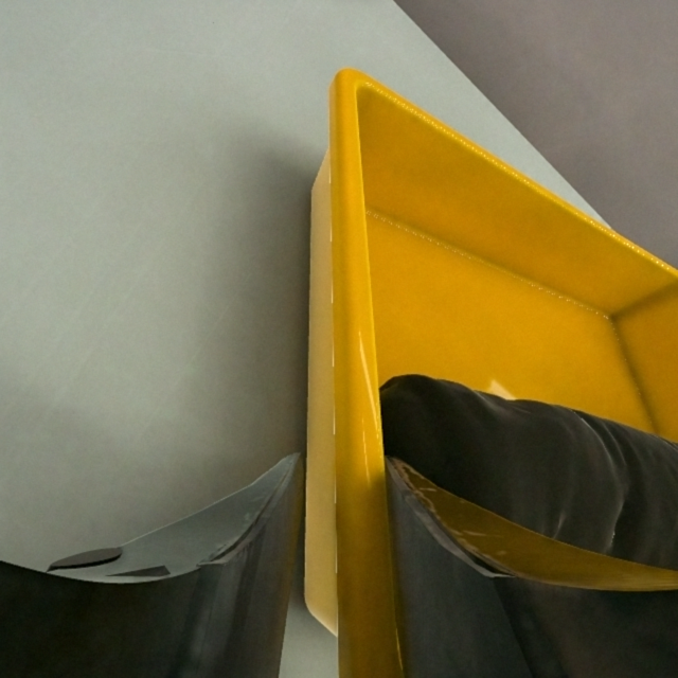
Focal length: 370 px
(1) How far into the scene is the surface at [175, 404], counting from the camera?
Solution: ~14.0 centimetres
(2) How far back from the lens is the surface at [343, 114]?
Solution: ~16.0 centimetres
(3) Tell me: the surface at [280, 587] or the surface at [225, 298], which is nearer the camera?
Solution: The surface at [280, 587]
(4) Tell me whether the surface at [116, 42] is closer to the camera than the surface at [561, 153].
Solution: Yes
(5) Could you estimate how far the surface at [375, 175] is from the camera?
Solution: ~22.6 centimetres
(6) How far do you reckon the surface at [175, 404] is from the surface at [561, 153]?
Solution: ~65.2 centimetres
